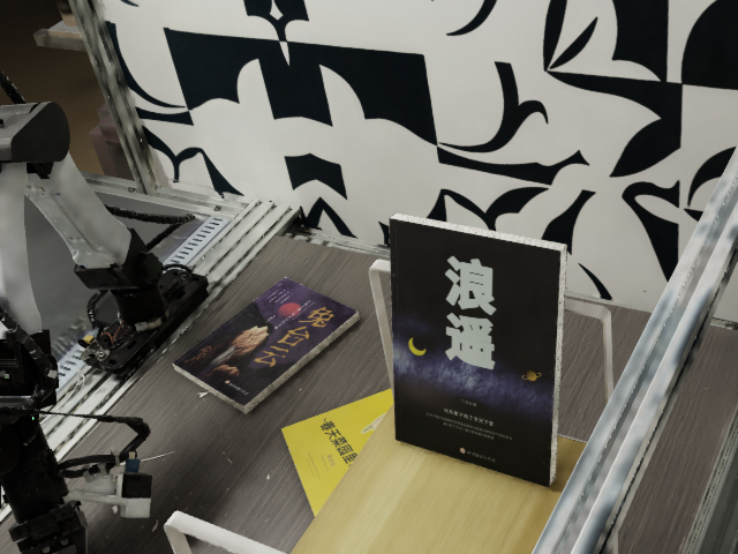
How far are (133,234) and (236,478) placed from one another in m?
0.345

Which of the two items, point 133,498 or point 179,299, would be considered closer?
point 133,498

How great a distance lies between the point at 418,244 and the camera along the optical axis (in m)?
0.803

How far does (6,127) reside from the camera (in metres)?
1.042

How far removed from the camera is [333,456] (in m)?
1.163

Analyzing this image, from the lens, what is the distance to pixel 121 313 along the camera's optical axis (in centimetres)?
137.4

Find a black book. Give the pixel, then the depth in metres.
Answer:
(451, 354), 0.827 metres

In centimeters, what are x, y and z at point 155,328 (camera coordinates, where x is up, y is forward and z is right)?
(-6.9, 137.8, -28.8)

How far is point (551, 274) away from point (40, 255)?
3.548ft

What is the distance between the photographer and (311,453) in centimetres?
117.3

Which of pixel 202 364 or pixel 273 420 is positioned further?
pixel 202 364

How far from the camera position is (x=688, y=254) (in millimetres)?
716

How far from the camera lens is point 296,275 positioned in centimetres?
146.8

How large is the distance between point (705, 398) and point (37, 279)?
0.984m

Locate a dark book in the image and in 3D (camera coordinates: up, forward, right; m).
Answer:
[278,346], at (-0.091, 1.329, -0.118)

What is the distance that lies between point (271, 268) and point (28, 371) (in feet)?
1.639

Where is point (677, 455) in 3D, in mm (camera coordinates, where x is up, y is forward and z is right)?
(-191, 1097, 331)

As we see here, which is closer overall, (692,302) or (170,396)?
(692,302)

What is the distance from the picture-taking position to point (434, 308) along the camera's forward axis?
819mm
